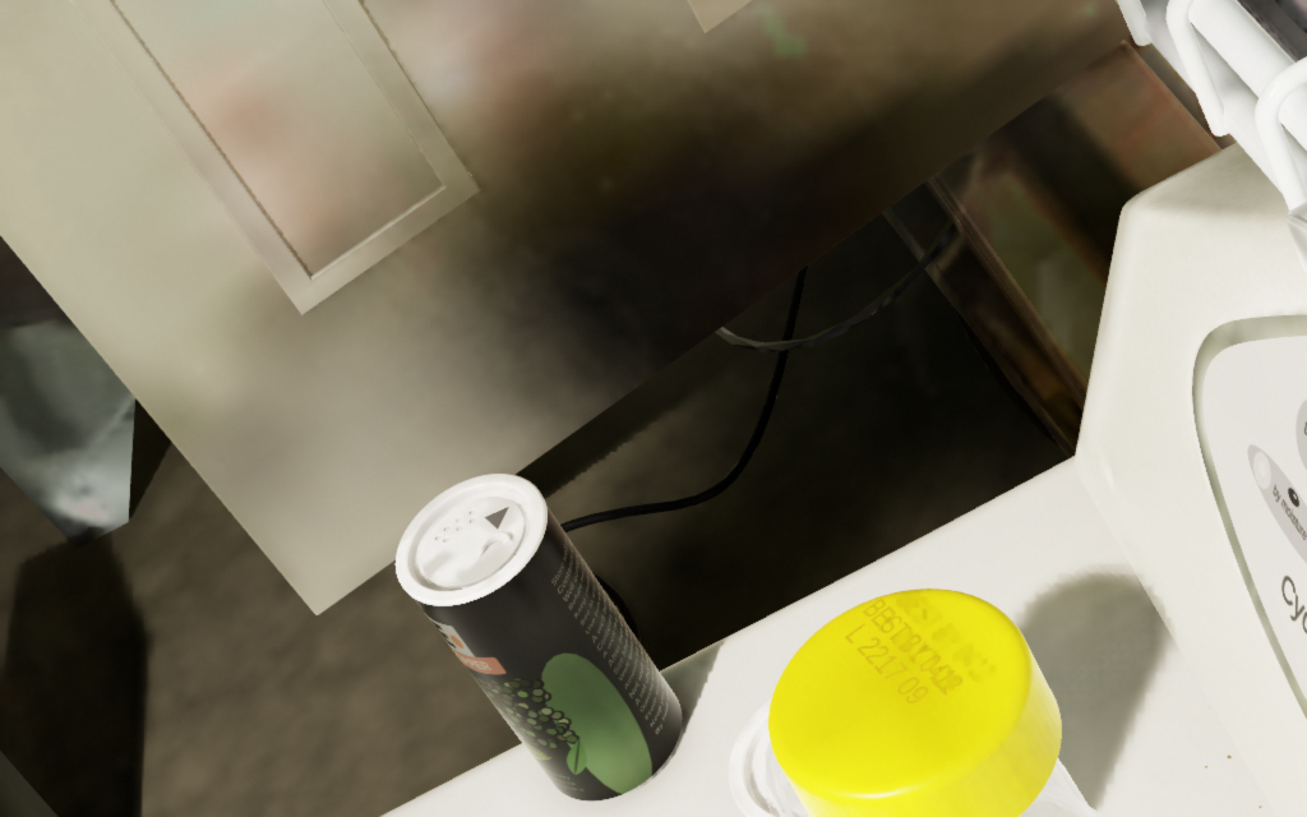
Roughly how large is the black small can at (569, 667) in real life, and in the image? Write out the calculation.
True span ~ 9.6 cm
Edge pixels: (437, 495), (652, 775)
Apparent span = sqrt((652 - 437)**2 + (775 - 495)**2) = 353 px
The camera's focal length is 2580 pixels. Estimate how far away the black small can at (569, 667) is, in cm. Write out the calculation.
Distance from the camera = focal length * true span / apparent span = 2580 * 9.6 / 353 = 70.2 cm
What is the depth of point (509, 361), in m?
1.861
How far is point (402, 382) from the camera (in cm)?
182.9
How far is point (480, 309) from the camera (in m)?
1.826
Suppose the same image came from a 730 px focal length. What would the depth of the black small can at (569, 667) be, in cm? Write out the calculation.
Distance from the camera = focal length * true span / apparent span = 730 * 9.6 / 353 = 19.9 cm
